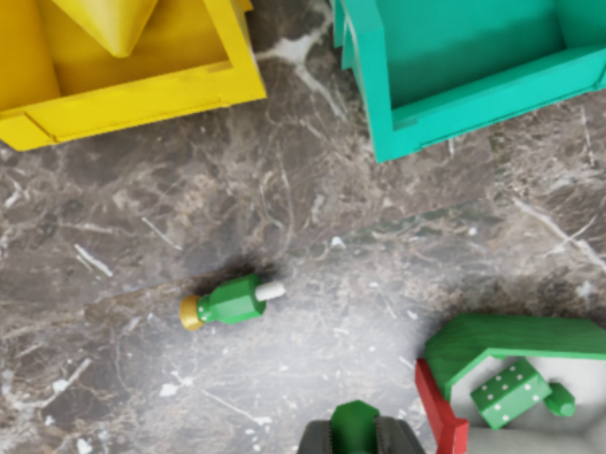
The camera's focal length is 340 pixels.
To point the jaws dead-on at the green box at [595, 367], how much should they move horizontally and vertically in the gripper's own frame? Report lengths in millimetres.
136 mm to the right, then 63 mm down
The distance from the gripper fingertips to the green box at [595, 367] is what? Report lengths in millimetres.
About 173 mm
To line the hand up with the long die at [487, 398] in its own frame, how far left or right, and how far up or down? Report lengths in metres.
0.075 m to the right, then 0.072 m down
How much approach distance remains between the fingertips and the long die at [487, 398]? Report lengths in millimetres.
About 75 mm
